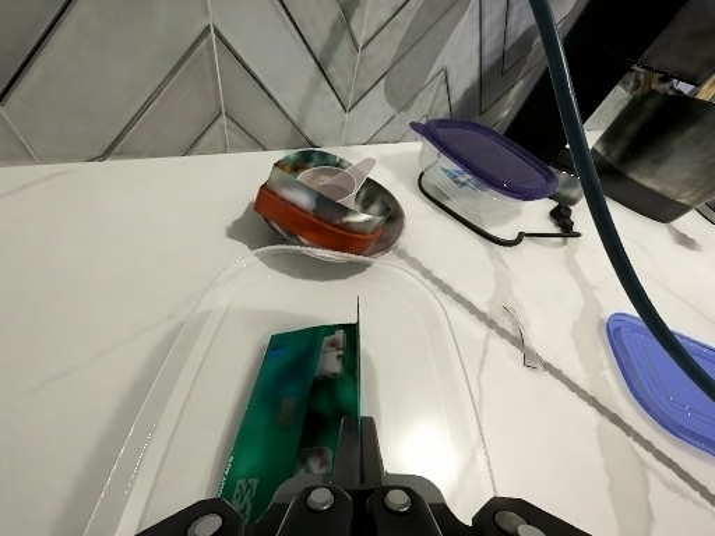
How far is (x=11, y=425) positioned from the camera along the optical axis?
11.8 cm

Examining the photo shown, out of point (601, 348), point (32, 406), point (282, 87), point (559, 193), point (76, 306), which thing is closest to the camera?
point (32, 406)

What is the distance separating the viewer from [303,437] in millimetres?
118

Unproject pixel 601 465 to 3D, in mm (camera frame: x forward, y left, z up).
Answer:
(169, -157, -127)

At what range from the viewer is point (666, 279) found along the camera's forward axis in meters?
0.344

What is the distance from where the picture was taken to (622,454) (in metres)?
0.177

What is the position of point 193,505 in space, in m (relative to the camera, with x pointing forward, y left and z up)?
(0.047, 0.029, -0.043)

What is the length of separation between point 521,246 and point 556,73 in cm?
19.4

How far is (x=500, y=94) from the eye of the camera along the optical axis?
1.561 ft

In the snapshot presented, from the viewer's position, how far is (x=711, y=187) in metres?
0.409

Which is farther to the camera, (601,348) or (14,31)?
(601,348)

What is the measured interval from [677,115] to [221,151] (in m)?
0.649

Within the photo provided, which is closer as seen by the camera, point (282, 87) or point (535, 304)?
point (535, 304)

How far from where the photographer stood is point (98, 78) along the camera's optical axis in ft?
0.663

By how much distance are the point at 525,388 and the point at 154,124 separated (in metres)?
0.383

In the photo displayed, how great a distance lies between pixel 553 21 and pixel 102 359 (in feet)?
1.066

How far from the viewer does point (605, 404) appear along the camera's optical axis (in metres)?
0.199
